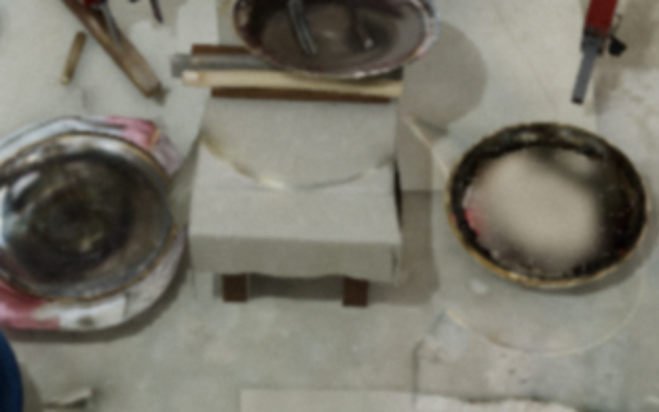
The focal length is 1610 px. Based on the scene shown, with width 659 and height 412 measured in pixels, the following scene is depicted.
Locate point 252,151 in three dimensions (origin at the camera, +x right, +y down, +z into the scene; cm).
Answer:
(-11.6, -8.2, 241.1)

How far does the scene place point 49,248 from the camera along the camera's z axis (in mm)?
2527

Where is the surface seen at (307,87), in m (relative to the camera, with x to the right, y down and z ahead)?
(-0.034, -0.180, 2.444)

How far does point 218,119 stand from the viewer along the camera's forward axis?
2.442 meters

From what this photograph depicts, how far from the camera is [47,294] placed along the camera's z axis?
2.455 m

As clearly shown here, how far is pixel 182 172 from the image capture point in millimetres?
2403

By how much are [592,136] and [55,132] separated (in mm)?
891

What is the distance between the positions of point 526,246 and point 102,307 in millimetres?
689

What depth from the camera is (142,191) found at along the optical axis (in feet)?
8.489

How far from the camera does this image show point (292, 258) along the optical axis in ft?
7.783

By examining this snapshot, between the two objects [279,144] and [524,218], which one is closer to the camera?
[279,144]

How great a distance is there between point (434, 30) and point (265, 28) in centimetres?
26.1

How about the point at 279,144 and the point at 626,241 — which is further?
the point at 626,241

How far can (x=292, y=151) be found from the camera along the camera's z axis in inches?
95.02

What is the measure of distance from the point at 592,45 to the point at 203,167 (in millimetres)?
714

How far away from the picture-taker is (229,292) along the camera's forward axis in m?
2.540
